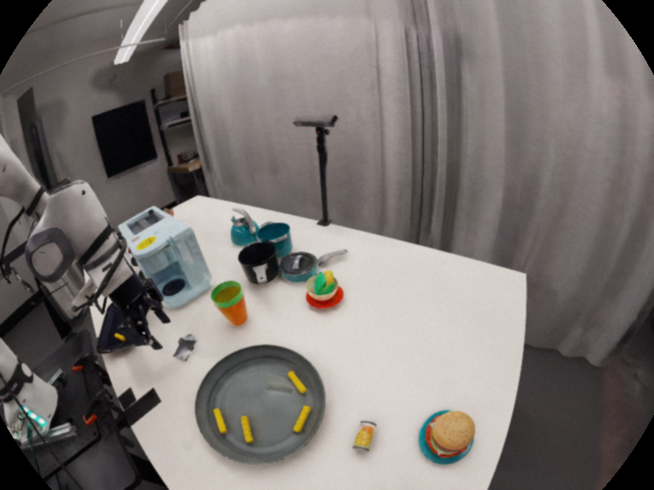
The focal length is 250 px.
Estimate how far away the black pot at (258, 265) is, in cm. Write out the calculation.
Actual span ≈ 10.4 cm
Opposite edges: (241, 267), (277, 258)
Span in the image = √((277 - 241)² + (267 - 258)²) = 37 px
Distance from the camera = focal length · actual span / span in the image = 250 · 10.4 / 37 = 70.3 cm
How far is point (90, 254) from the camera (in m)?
0.27
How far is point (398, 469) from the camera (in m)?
0.28
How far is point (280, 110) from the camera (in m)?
1.39
